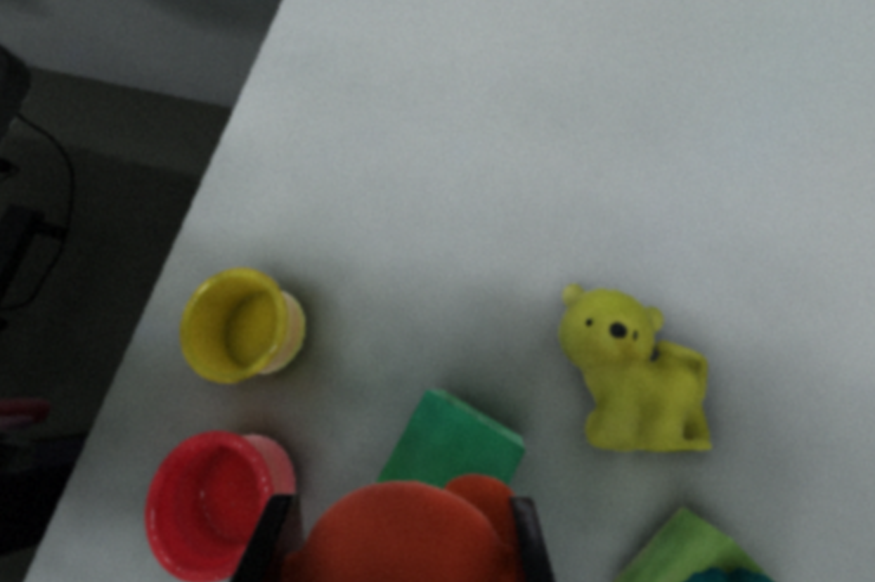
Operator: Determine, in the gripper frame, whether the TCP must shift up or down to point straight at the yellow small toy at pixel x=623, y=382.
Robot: It's down.
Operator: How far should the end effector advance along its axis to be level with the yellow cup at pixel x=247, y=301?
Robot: Approximately 17.2 cm.
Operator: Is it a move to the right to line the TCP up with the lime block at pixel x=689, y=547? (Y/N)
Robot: Y
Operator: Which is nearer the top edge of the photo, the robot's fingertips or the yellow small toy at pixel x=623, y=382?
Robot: The yellow small toy at pixel x=623, y=382 is nearer the top of the photo than the robot's fingertips.
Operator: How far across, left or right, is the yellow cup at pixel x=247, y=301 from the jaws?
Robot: 11.3 cm to the left, more or less.
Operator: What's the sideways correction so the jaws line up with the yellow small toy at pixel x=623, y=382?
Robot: Just about 10.2 cm to the right.
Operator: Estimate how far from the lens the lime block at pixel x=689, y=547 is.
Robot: I'd estimate 20.4 cm.
